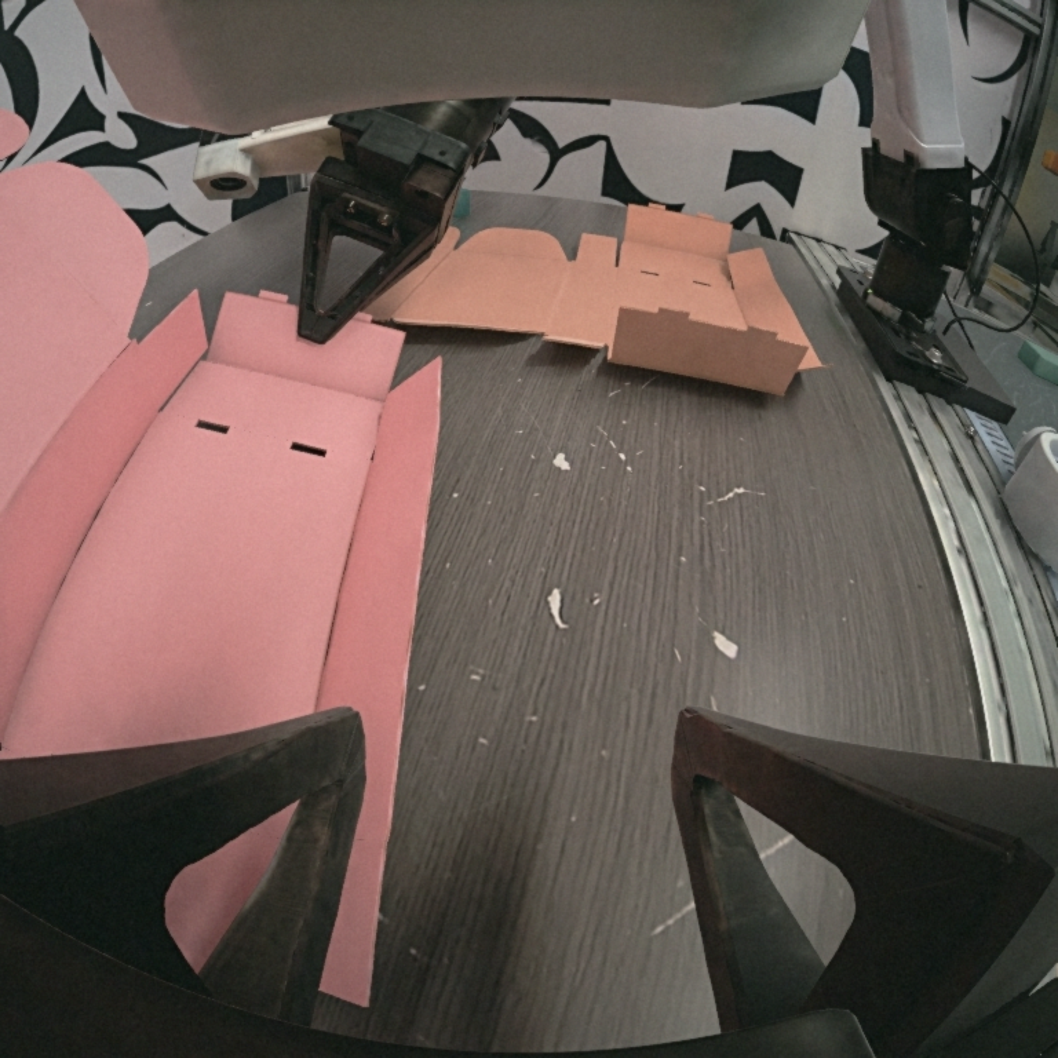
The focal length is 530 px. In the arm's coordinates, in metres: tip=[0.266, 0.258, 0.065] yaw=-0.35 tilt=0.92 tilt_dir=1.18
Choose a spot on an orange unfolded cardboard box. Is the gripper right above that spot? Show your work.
Orange unfolded cardboard box: at (557, 294)
Where the gripper would land: (511, 808)
Gap right in the picture ≈ 0.024 m
Gap up in the picture ≈ 0.327 m
Picture right, in the arm's axes = (cos(yaw), sin(yaw)) = (cos(-0.35), sin(-0.35)) = (0.939, -0.343)
Picture up, in the arm's axes = (-sin(yaw), cos(yaw)) = (0.343, 0.939)
Move = gap right × picture right + gap up × picture up = 0.024 × (0.939, -0.343) + 0.327 × (0.343, 0.939) = (0.135, 0.299) m
Target = tip + move = (0.266, 0.258) + (0.135, 0.299) = (0.401, 0.557) m
Length of the move = √(0.135² + 0.299²) = 0.328 m
Lined up (within 0.02 m)? 0.328 ≥ 0.02, so no
